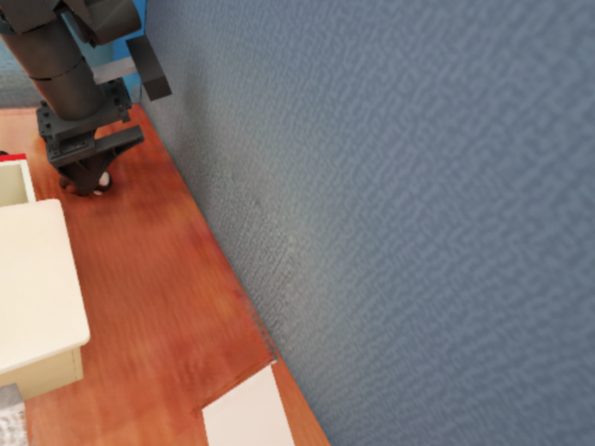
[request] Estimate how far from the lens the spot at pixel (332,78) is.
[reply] Looks like 30.3 cm.
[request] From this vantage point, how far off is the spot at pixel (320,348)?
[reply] The spot at pixel (320,348) sits about 40.7 cm away.
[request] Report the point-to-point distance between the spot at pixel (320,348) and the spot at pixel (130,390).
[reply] They're about 19.2 cm apart.
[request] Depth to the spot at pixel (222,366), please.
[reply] Close to 44.6 cm.
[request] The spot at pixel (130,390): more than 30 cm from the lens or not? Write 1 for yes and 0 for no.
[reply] 1
